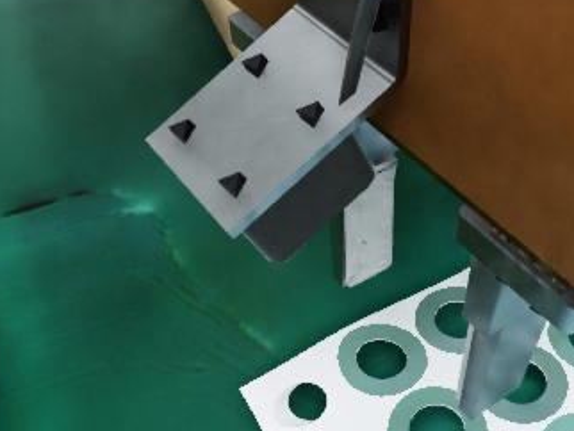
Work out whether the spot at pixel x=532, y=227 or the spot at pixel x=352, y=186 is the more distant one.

the spot at pixel x=352, y=186

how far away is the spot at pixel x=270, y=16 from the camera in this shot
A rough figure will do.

Somewhere near 15 cm.

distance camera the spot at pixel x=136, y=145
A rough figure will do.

Looks like 38 cm.

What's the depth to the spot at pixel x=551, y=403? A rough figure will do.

About 25 cm from the camera.

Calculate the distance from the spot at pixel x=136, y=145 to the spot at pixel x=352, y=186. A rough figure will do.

My estimate is 26 cm.

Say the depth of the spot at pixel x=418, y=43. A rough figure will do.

Approximately 12 cm.

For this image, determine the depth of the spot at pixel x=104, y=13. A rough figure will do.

Looks like 47 cm.

